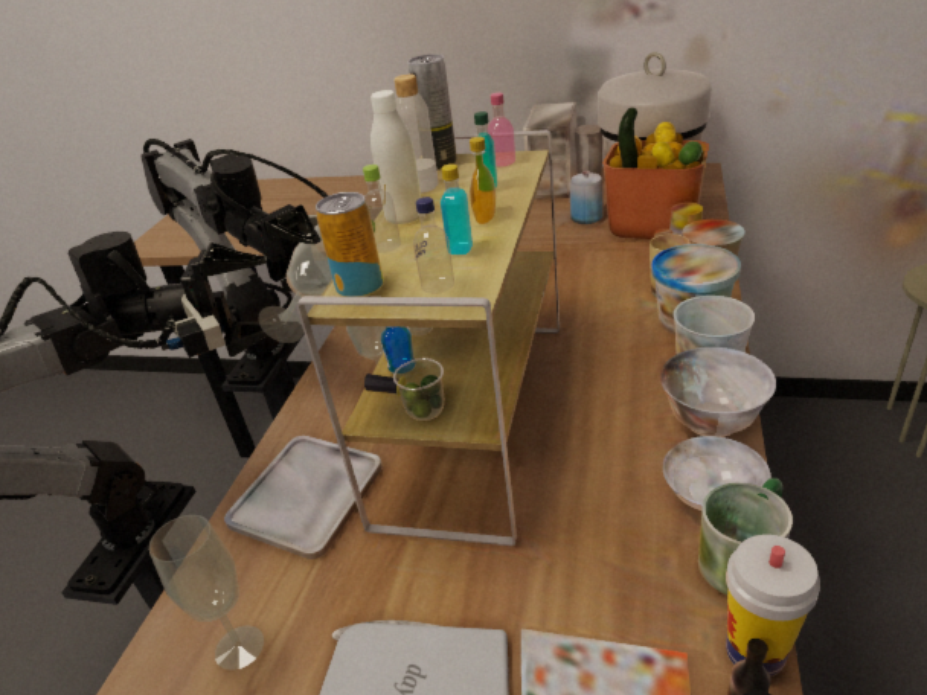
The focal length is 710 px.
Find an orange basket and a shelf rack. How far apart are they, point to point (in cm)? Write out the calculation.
Orange basket: pixel (645, 211), depth ≈ 152.1 cm
Shelf rack: pixel (506, 310), depth ≈ 107.9 cm
Offset in the image plane ≈ 41.5 cm
Depth offset = 152.1 - 107.9 = 44.2 cm
Distance = √(offset in the image plane² + depth offset²) = √(41.5² + 44.2²) = 60.6 cm
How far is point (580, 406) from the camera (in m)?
1.14
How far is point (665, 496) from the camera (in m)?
0.97
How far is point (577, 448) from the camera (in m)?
1.07
